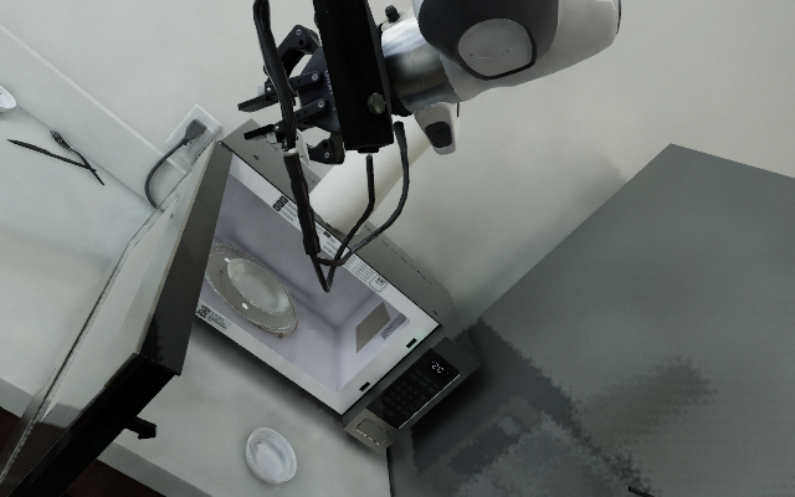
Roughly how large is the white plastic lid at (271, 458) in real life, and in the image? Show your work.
Real span ≈ 9.3 cm
Edges: (249, 436), (291, 478)
Span in the image = √((291 − 249)² + (478 − 436)²) = 59 px
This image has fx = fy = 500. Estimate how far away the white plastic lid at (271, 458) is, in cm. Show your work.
Distance from the camera = focal length × real span / span in the image = 500 × 9.3 / 59 = 78.8 cm
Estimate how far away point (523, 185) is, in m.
1.20
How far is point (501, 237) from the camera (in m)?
1.24
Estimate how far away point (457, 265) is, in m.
1.26
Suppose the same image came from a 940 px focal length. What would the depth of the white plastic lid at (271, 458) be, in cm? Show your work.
Distance from the camera = focal length × real span / span in the image = 940 × 9.3 / 59 = 148.2 cm
